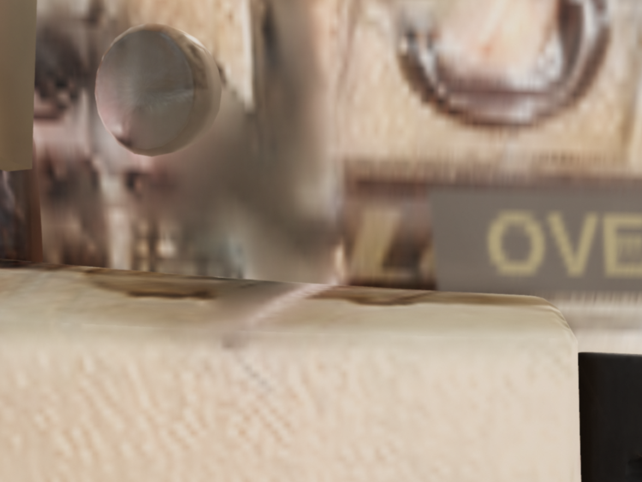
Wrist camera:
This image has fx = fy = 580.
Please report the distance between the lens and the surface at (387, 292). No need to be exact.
8 centimeters

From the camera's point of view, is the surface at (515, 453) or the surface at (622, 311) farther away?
the surface at (622, 311)

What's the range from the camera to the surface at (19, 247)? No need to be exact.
8 centimeters

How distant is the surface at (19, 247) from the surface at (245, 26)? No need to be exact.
4 centimeters

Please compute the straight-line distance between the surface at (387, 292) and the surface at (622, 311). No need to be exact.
4 centimeters

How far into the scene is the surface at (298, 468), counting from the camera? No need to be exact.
7 centimeters

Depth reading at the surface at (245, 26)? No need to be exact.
8 centimeters

